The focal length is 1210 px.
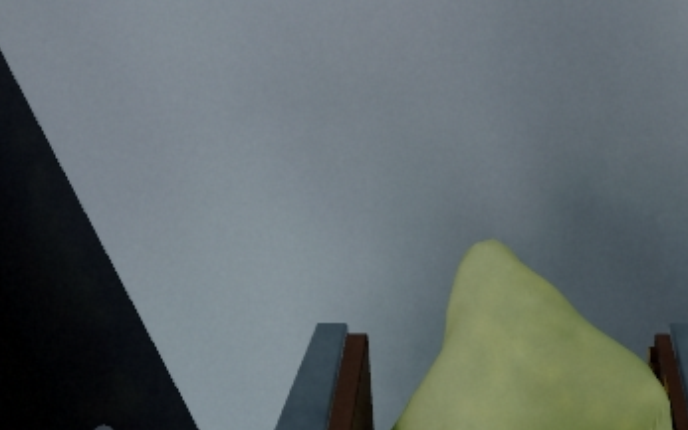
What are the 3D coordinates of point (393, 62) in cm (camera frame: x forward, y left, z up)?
(29.0, -1.2, 3.6)

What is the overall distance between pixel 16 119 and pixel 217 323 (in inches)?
16.91

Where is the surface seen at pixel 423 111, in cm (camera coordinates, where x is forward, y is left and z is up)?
(29.0, -1.9, 2.4)

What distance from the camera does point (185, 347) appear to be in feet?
0.993

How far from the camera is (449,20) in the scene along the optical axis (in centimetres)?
28.8

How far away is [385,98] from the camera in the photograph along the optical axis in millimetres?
291

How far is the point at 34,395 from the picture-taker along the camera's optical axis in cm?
70.9

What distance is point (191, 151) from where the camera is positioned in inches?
11.75

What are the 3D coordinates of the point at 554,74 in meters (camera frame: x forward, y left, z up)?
(0.285, -0.050, 0.033)

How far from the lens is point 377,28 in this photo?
290 millimetres

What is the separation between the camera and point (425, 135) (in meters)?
0.291

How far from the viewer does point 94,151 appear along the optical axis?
0.302 meters

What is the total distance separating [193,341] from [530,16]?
0.113 metres

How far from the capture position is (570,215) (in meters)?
0.287
